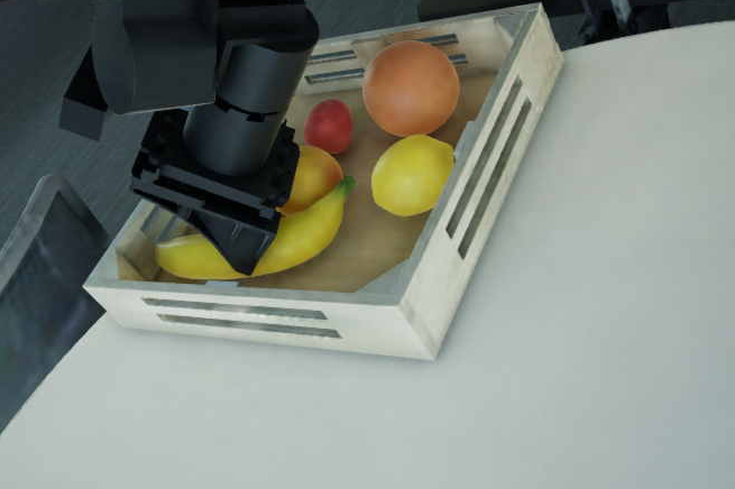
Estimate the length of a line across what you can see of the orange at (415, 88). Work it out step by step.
True size ≈ 7.2 cm
Edges: (362, 88), (458, 88)
Apparent size = 458 - 362 = 96 px
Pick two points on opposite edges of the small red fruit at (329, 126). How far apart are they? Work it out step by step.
True size ≈ 4.0 cm
Edges: (303, 126), (352, 126)
Apparent size = 352 - 303 = 49 px
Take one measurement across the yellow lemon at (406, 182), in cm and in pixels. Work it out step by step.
True size ≈ 5.8 cm
Edges: (392, 213), (428, 136)
Apparent size = √((428 - 392)² + (213 - 136)²) = 85 px
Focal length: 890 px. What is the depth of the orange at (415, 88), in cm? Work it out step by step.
Distance = focal length × true size / apparent size = 890 × 7.2 / 96 = 66.8 cm
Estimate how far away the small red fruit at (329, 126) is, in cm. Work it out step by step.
Distance = focal length × true size / apparent size = 890 × 4.0 / 49 = 72.7 cm
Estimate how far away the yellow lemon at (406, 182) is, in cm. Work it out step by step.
Distance = focal length × true size / apparent size = 890 × 5.8 / 85 = 60.7 cm
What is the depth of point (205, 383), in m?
0.642
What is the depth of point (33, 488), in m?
0.660
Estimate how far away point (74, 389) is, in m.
0.714
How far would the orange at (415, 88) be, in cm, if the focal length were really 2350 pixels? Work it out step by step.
Distance = focal length × true size / apparent size = 2350 × 7.2 / 96 = 176.2 cm
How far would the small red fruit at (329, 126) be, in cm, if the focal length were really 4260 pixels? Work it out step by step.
Distance = focal length × true size / apparent size = 4260 × 4.0 / 49 = 347.8 cm
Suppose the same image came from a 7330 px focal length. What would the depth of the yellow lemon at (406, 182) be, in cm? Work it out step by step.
Distance = focal length × true size / apparent size = 7330 × 5.8 / 85 = 500.2 cm
